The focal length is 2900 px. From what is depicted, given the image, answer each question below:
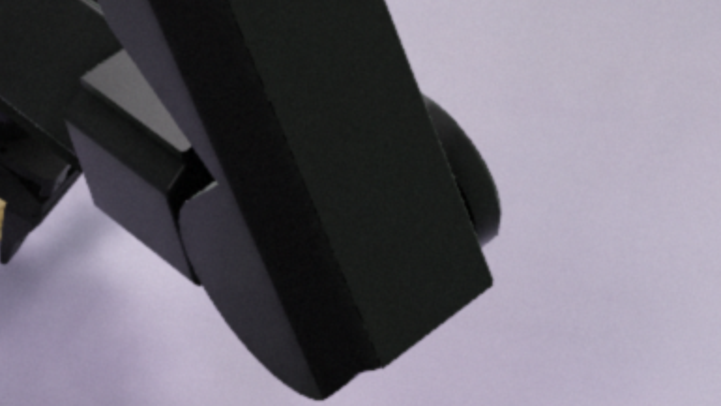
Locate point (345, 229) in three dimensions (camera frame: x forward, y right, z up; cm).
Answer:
(115.3, -0.6, -1.0)

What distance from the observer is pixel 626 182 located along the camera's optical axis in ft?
5.310

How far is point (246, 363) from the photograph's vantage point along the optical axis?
1.484 m

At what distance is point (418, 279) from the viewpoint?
1.183m

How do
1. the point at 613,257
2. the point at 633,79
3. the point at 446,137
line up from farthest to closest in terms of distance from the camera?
the point at 633,79 > the point at 613,257 > the point at 446,137

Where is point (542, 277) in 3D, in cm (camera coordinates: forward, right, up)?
(154.4, 9.6, -4.0)

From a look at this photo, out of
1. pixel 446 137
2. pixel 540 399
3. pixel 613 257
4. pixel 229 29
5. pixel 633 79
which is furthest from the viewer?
pixel 633 79

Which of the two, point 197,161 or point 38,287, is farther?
point 38,287

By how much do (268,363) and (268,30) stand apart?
0.184 metres

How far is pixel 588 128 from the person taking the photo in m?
1.665

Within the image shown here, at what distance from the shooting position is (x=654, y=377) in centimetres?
147.3

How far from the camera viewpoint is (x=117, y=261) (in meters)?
1.559

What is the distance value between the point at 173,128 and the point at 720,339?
400mm

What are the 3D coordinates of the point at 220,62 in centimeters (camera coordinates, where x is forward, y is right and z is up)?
(110.6, -5.4, 5.4)

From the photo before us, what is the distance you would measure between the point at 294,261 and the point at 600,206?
0.469 meters

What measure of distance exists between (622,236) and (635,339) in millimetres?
92

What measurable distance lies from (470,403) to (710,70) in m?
0.349

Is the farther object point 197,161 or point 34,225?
point 34,225

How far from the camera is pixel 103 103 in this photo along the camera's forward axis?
4.083 feet

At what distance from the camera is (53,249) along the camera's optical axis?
1.568 m

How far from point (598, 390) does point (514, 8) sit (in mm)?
378

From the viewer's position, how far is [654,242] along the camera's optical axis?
5.154 ft

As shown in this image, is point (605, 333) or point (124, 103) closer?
point (124, 103)
